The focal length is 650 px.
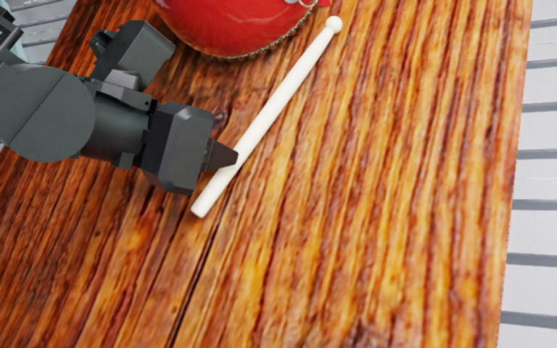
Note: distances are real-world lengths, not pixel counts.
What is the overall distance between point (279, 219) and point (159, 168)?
0.128 m

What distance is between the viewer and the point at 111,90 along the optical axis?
1.564ft

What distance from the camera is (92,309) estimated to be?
0.580m

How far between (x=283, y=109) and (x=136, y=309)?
0.220 meters

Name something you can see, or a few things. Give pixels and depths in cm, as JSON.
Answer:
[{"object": "wooden drumstick", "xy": [247, 141], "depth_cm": 57.3}]

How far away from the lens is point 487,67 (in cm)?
51.1

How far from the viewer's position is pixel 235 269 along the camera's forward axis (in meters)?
0.527

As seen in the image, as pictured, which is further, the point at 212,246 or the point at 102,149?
the point at 212,246

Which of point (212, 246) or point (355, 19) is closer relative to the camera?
point (212, 246)

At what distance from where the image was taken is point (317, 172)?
1.765 ft

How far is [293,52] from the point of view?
628 mm

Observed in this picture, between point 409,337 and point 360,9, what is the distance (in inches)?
12.74

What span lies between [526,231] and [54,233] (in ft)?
1.496

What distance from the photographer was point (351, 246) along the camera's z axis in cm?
48.6

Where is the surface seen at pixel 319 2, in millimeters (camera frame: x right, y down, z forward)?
(41, -171, 644)

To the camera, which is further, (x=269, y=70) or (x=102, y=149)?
(x=269, y=70)

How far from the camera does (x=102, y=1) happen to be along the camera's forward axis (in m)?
0.859

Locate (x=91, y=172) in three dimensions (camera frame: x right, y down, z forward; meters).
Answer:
(-0.197, -0.002, 0.683)
